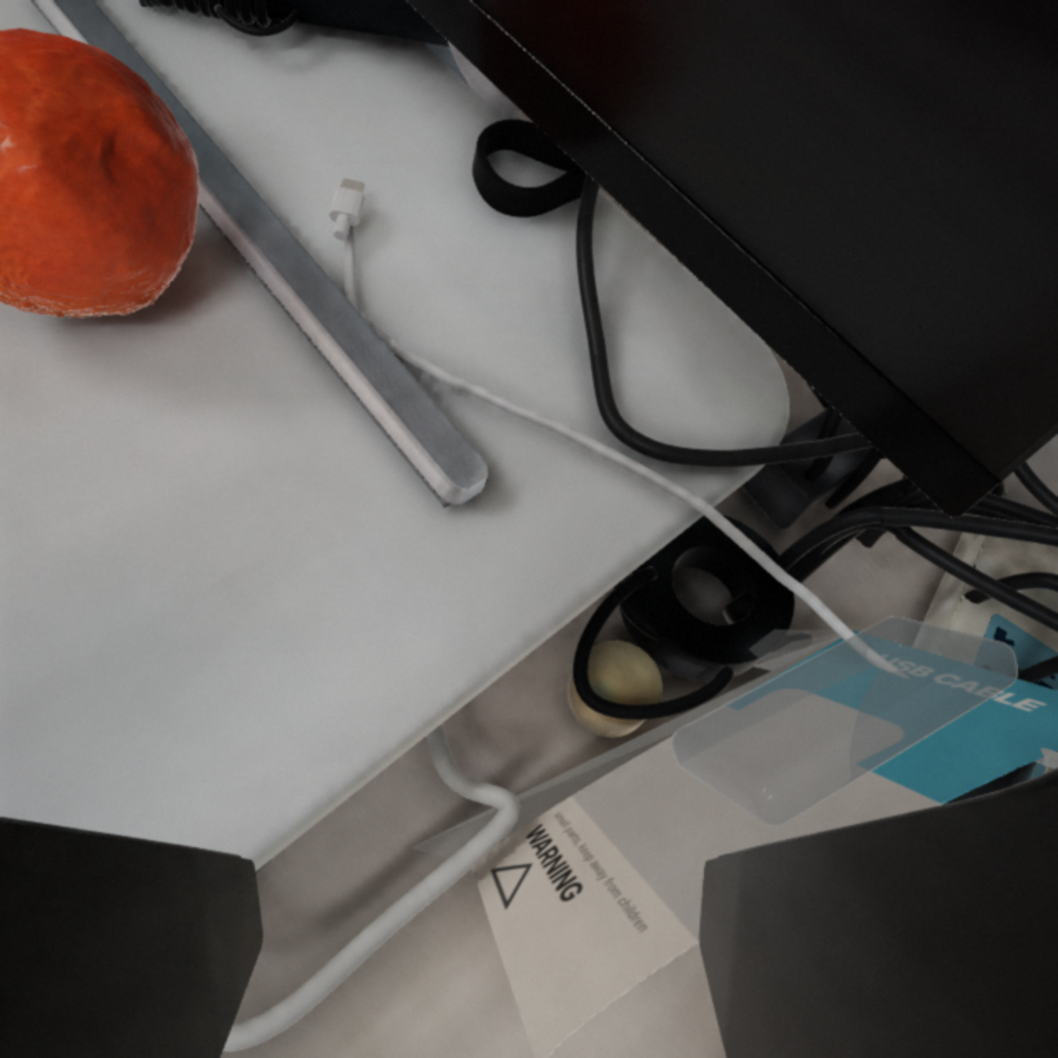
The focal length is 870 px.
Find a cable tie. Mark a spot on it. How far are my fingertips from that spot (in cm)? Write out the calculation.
Where the fingertips would meet: pixel (481, 896), depth ≈ 9.9 cm
Cable tie: pixel (522, 130), depth ≈ 34.3 cm
Ahead = object depth - fingertip depth = 34.3 - 9.9 = 24.4 cm
Right of the fingertips ≈ 0.3 cm
Down from the fingertips ≈ -19.8 cm
Straight-line distance = √(ahead² + right² + down²) = √(24.4² + 0.3² + (-19.8)²) = 31.4 cm
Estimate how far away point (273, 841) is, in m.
0.213
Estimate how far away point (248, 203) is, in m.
0.297
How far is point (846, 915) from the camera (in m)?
0.057
